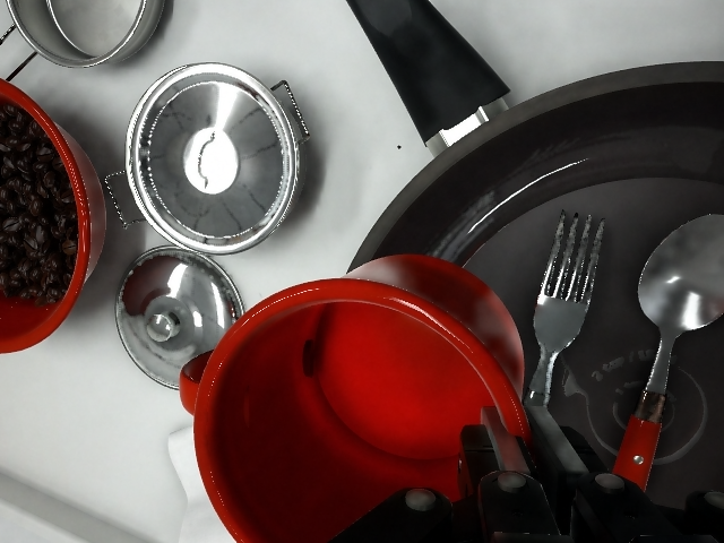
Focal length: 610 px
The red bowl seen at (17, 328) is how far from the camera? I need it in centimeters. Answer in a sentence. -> Its depth is about 37.2 centimeters.
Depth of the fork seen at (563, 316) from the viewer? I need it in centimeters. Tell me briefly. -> Maybe 29.8 centimeters.
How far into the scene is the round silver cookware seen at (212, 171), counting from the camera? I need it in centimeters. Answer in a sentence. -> It's about 31.9 centimeters away.
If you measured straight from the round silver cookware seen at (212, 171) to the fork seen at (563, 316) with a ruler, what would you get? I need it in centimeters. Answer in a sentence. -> It's about 19.3 centimeters.
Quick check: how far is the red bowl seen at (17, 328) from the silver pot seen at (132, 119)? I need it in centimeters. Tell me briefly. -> Best guess: 15.1 centimeters.
